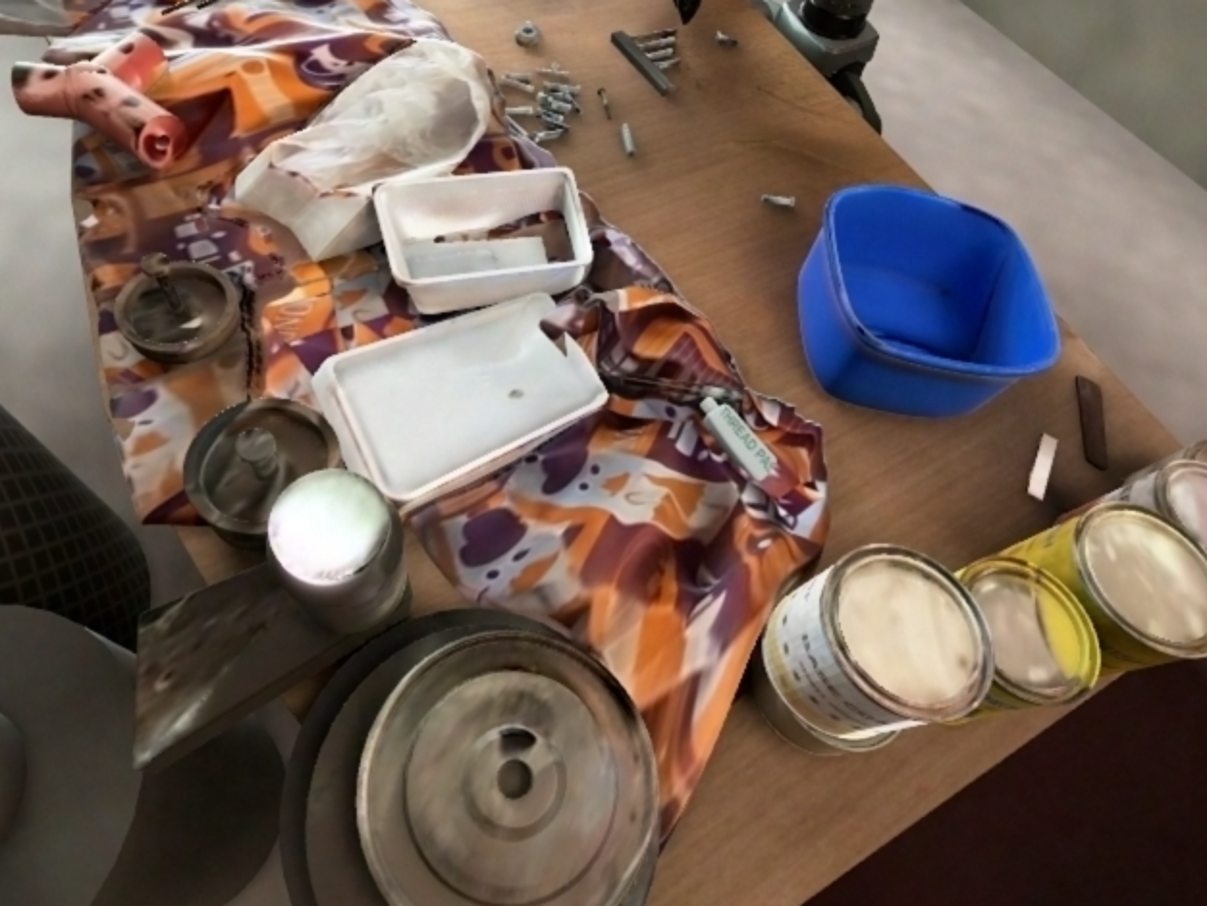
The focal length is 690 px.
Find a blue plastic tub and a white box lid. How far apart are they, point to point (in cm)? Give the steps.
Blue plastic tub: pixel (870, 317), depth ~ 71.2 cm
White box lid: pixel (394, 398), depth ~ 58.9 cm
Gap across the image ~ 47.4 cm
Depth gap = 71.2 - 58.9 = 12.3 cm
Total distance = sqrt(gap across the image**2 + depth gap**2) = sqrt(47.4**2 + 12.3**2) = 49.0 cm
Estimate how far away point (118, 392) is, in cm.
57.5
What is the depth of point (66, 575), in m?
0.92
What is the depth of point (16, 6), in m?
0.78
